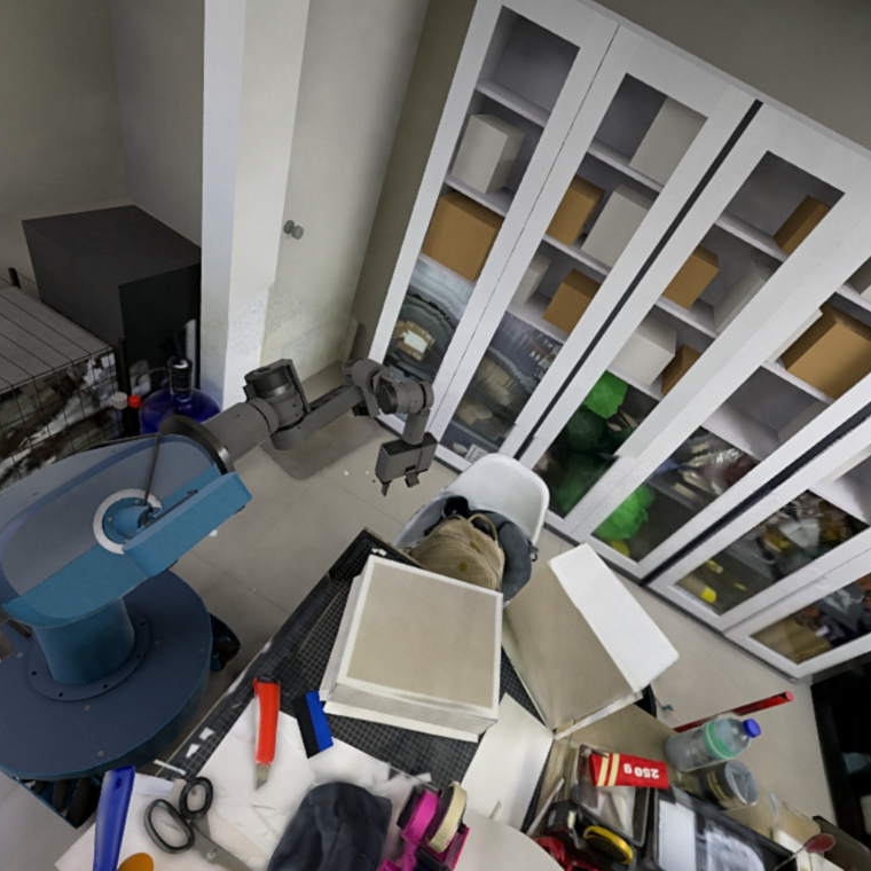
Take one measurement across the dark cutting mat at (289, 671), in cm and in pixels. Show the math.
Actual span ≈ 12.5 cm
Edge pixels: (262, 649), (312, 691)
Span in pixels = √((312 - 262)² + (691 - 649)²) = 65 px
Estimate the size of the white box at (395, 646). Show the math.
Actual span ≈ 33.4 cm
Edge pixels: (339, 630), (499, 677)
Span in pixels = √((499 - 339)² + (677 - 630)²) = 167 px
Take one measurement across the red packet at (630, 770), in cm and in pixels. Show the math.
Actual span ≈ 15.3 cm
Edge pixels: (589, 768), (666, 772)
Span in pixels = √((666 - 589)² + (772 - 768)²) = 77 px
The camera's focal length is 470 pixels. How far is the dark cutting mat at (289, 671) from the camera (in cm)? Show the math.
Depth = focal length × actual span / span in pixels = 470 × 12.5 / 65 = 90.4 cm
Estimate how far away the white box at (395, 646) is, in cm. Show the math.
Depth = focal length × actual span / span in pixels = 470 × 33.4 / 167 = 94.0 cm
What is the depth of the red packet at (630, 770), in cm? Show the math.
Depth = focal length × actual span / span in pixels = 470 × 15.3 / 77 = 93.4 cm
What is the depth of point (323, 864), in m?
0.703
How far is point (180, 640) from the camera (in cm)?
131.5
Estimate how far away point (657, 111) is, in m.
1.691
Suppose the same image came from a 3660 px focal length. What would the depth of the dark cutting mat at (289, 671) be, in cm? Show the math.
Depth = focal length × actual span / span in pixels = 3660 × 12.5 / 65 = 703.8 cm
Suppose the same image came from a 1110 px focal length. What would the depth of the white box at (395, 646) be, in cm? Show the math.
Depth = focal length × actual span / span in pixels = 1110 × 33.4 / 167 = 222.0 cm
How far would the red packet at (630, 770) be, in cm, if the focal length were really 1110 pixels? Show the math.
Depth = focal length × actual span / span in pixels = 1110 × 15.3 / 77 = 220.6 cm
